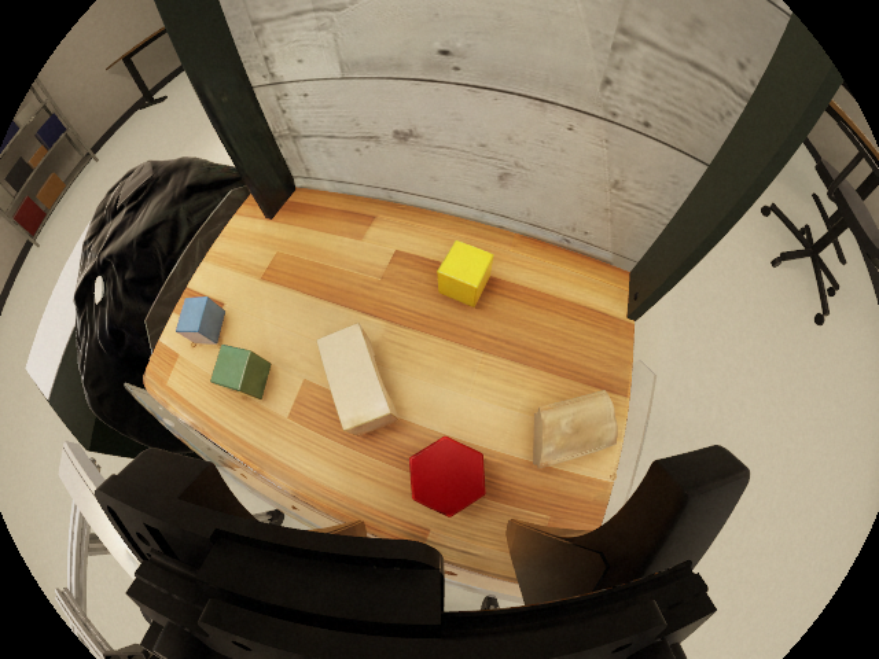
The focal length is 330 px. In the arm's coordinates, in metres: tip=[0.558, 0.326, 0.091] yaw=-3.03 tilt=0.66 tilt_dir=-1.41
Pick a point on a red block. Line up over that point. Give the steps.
Red block: pixel (448, 468)
Going straight down, the gripper lands at: (439, 513)
Error right in the picture ≈ 0.006 m
Error up in the picture ≈ 0.029 m
Picture right, in the arm's axes = (cos(yaw), sin(yaw)) = (cos(-3.03), sin(-3.03)) = (-0.994, -0.111)
Picture up, in the arm's axes = (-sin(yaw), cos(yaw)) = (0.111, -0.994)
Move = error right * picture right + error up * picture up = 0.006 * (-0.994, -0.111) + 0.029 * (0.111, -0.994) = (-0.003, -0.029) m
New position = tip + move = (0.558, 0.326) + (-0.003, -0.029) = (0.555, 0.297) m
Length of the move = sqrt((-0.003)^2 + (-0.029)^2) = 0.029 m
Lined up already (within 0.02 m)? 0.029 >= 0.02, so no
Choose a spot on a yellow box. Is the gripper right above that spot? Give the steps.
Yellow box: pixel (459, 283)
Going straight down, the gripper lands at: (439, 513)
Error right in the picture ≈ 0.015 m
Error up in the picture ≈ 0.142 m
Picture right, in the arm's axes = (cos(yaw), sin(yaw)) = (cos(-3.03), sin(-3.03)) = (-0.994, -0.111)
Picture up, in the arm's axes = (-sin(yaw), cos(yaw)) = (0.111, -0.994)
Move = error right * picture right + error up * picture up = 0.015 * (-0.994, -0.111) + 0.142 * (0.111, -0.994) = (0.001, -0.143) m
New position = tip + move = (0.558, 0.326) + (0.001, -0.143) = (0.559, 0.183) m
Length of the move = sqrt(0.001^2 + (-0.143)^2) = 0.143 m
Lined up (within 0.02 m)? 0.143 >= 0.02, so no
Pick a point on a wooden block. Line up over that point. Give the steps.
Wooden block: pixel (580, 435)
Going straight down, the gripper lands at: (439, 513)
Error right in the picture ≈ 0.082 m
Error up in the picture ≈ 0.043 m
Picture right, in the arm's axes = (cos(yaw), sin(yaw)) = (cos(-3.03), sin(-3.03)) = (-0.994, -0.111)
Picture up, in the arm's axes = (-sin(yaw), cos(yaw)) = (0.111, -0.994)
Move = error right * picture right + error up * picture up = 0.082 * (-0.994, -0.111) + 0.043 * (0.111, -0.994) = (-0.077, -0.052) m
New position = tip + move = (0.558, 0.326) + (-0.077, -0.052) = (0.481, 0.274) m
Length of the move = sqrt((-0.077)^2 + (-0.052)^2) = 0.093 m
Lined up already (within 0.02 m)? 0.093 >= 0.02, so no
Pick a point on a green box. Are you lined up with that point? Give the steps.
Green box: pixel (227, 372)
Going straight down, the gripper lands at: (439, 513)
Error right in the picture ≈ -0.140 m
Error up in the picture ≈ 0.081 m
Picture right, in the arm's axes = (cos(yaw), sin(yaw)) = (cos(-3.03), sin(-3.03)) = (-0.994, -0.111)
Picture up, in the arm's axes = (-sin(yaw), cos(yaw)) = (0.111, -0.994)
Move = error right * picture right + error up * picture up = -0.140 * (-0.994, -0.111) + 0.081 * (0.111, -0.994) = (0.148, -0.065) m
New position = tip + move = (0.558, 0.326) + (0.148, -0.065) = (0.706, 0.261) m
Length of the move = sqrt(0.148^2 + (-0.065)^2) = 0.162 m
Lined up (within 0.02 m)? 0.162 >= 0.02, so no
